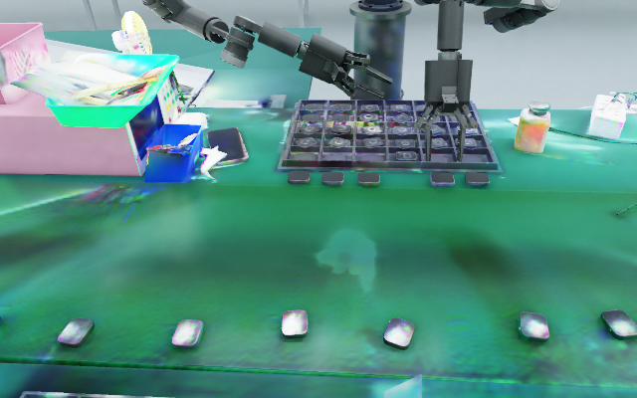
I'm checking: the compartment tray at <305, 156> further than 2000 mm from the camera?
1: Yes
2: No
2: No
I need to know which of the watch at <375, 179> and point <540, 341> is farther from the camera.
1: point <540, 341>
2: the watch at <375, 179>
2: the watch at <375, 179>
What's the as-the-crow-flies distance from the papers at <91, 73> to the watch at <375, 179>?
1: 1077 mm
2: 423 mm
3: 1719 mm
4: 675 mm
4: 675 mm
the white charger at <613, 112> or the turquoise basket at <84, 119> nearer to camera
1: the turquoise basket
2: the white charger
1: the turquoise basket
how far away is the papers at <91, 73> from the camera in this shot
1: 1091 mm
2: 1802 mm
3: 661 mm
1: 1091 mm
